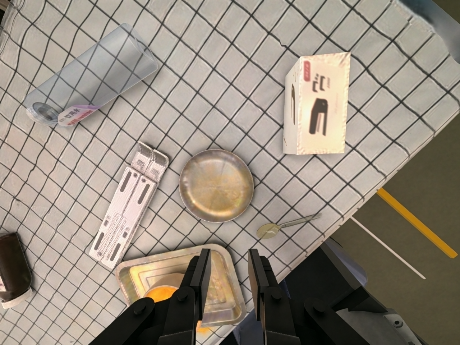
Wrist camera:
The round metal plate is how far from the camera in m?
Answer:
Approximately 0.280 m.
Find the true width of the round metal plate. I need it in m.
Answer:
Approximately 0.140 m.
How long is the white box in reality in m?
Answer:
Approximately 0.125 m.
